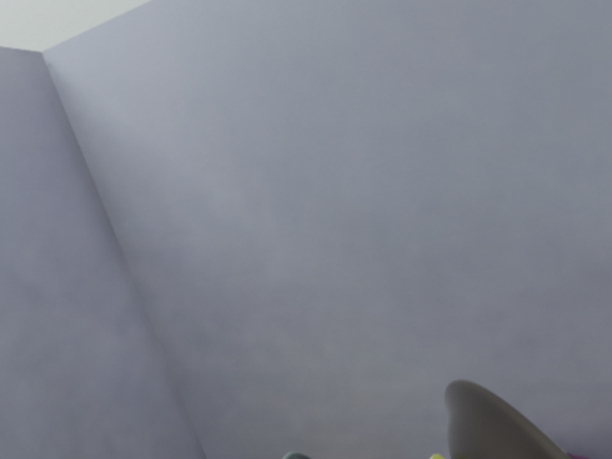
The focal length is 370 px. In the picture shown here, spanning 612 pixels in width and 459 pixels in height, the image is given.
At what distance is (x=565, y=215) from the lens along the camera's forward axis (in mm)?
536

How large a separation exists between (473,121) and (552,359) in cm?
37.2

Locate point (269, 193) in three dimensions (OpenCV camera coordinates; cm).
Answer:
(-6.1, -5.5, 56.2)

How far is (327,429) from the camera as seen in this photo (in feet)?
2.37

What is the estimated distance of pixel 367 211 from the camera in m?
0.56

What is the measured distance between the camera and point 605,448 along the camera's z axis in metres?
0.67

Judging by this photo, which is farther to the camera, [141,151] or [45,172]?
[141,151]

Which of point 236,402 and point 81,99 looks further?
point 236,402

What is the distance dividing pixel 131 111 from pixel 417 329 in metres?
0.56

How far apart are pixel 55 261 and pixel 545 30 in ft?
2.20

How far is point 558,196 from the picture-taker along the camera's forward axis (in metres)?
0.53

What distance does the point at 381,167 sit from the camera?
53.4cm

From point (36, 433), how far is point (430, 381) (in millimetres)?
575

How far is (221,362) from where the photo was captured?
689 mm

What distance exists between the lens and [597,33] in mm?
462

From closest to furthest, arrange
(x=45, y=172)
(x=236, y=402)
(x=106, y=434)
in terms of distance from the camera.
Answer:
(x=45, y=172), (x=106, y=434), (x=236, y=402)

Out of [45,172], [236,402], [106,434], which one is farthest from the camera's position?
[236,402]

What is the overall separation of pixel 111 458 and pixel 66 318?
22.2cm

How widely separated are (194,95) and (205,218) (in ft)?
0.62

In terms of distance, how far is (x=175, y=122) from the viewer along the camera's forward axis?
1.756 ft

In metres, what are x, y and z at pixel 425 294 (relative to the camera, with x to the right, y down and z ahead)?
(0.168, 0.096, 0.598)

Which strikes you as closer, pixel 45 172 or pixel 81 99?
pixel 45 172

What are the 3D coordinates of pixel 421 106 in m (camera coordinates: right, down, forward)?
(0.139, -0.157, 0.502)
